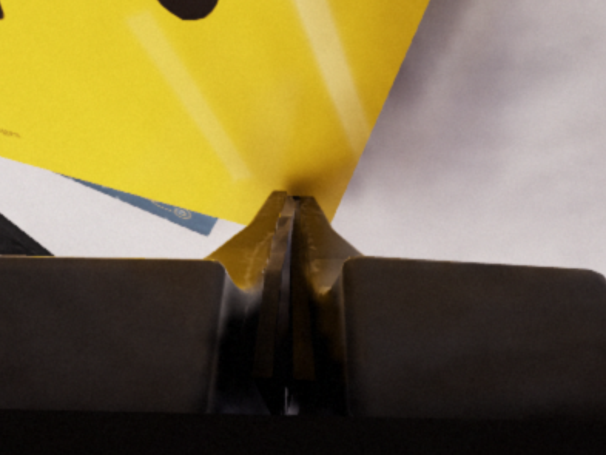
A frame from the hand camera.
From the lens, point [10, 150] is about 6.4 in away.
Point [472, 122] appears at a camera distance of 5.8 in.
Point [131, 175] sits 6.3 in from the camera.
Checking point [68, 17] against point [125, 105], the one with less depth is point [68, 17].
Point [503, 43] has a depth from the camera of 4.9 in.
From where the picture was taken, point [600, 99] is about 5.2 in away.
